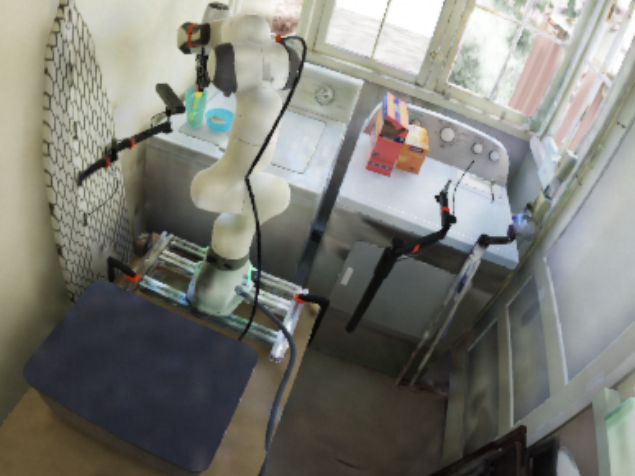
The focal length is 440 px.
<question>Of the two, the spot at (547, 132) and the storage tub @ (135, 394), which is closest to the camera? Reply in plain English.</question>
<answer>In the depth comparison of the spot at (547, 132) and the storage tub @ (135, 394), the closer one is the storage tub @ (135, 394).</answer>
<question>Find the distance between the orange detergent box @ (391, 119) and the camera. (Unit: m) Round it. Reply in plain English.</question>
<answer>In camera coordinates, the orange detergent box @ (391, 119) has a depth of 1.5 meters.</answer>
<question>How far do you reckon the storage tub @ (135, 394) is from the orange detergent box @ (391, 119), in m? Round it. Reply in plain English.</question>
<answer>In the real scene, the storage tub @ (135, 394) and the orange detergent box @ (391, 119) are separated by 1.2 meters, point to point.</answer>
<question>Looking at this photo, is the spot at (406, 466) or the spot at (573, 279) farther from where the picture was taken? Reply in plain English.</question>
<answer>Between the spot at (406, 466) and the spot at (573, 279), the greater distance from the camera belongs to the spot at (406, 466).</answer>
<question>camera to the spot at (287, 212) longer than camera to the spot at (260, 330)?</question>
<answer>Yes</answer>
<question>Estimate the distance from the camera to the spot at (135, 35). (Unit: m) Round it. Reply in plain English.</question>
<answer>Measured from the camera, the spot at (135, 35) is 1.3 meters away.</answer>
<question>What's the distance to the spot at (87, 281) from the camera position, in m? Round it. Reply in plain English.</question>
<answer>In camera coordinates, the spot at (87, 281) has a depth of 1.4 meters.</answer>
